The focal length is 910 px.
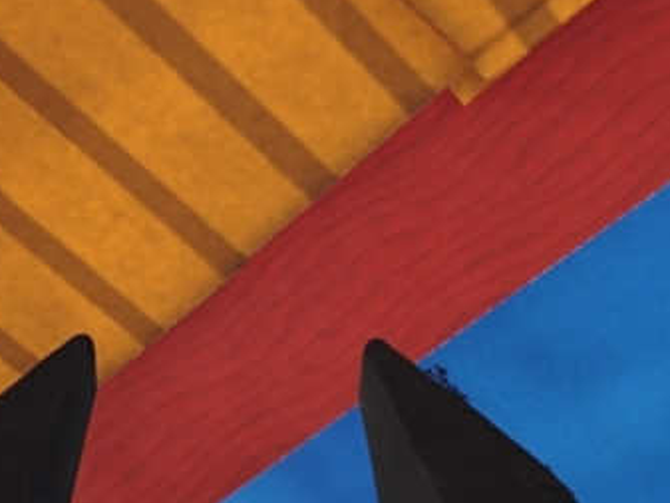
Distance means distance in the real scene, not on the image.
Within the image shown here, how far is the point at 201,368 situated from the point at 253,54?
78 mm

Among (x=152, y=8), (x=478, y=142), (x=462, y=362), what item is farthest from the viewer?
(x=462, y=362)

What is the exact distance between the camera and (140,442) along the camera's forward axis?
0.727 ft

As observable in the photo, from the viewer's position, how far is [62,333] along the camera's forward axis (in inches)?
7.85

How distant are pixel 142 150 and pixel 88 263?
0.029 metres

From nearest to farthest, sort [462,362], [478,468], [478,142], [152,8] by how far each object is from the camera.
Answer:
[478,468], [152,8], [478,142], [462,362]

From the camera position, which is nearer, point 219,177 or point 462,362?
point 219,177

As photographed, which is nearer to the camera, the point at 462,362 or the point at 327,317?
the point at 327,317

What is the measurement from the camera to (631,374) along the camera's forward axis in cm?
31.7

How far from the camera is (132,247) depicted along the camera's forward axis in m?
0.191

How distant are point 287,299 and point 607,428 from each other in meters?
0.168

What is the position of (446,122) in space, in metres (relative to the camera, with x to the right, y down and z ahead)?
(0.022, -0.026, 0.189)

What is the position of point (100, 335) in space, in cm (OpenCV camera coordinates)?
(-5.3, 1.9, 20.0)

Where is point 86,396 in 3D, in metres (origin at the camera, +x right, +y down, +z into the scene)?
(-0.031, 0.018, 0.110)

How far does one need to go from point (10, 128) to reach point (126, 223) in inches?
1.21

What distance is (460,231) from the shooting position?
20.1 centimetres

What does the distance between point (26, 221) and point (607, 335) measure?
19.9 centimetres

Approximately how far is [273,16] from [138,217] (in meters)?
0.050

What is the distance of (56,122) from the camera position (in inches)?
6.92

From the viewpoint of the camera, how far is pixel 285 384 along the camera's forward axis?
21.7 cm

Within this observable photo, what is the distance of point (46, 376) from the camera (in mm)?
101

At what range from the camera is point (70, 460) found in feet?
0.346
